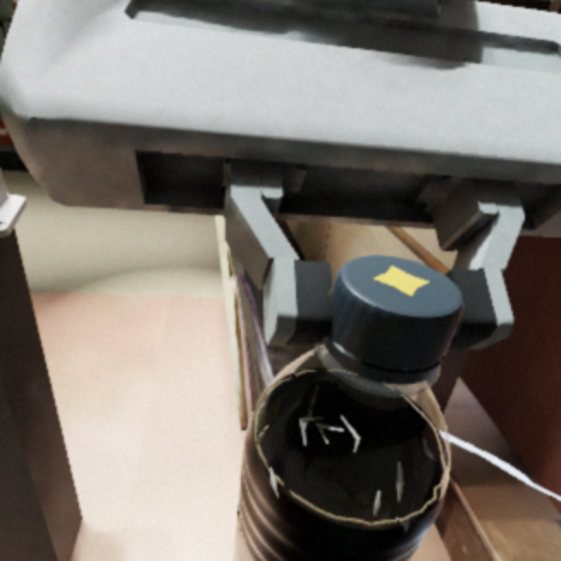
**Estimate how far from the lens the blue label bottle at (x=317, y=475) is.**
10.2 centimeters.

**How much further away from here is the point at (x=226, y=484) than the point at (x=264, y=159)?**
92.9 centimeters.

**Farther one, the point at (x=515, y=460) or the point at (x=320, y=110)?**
The point at (x=515, y=460).

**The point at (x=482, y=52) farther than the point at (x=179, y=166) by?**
2.4 centimeters.

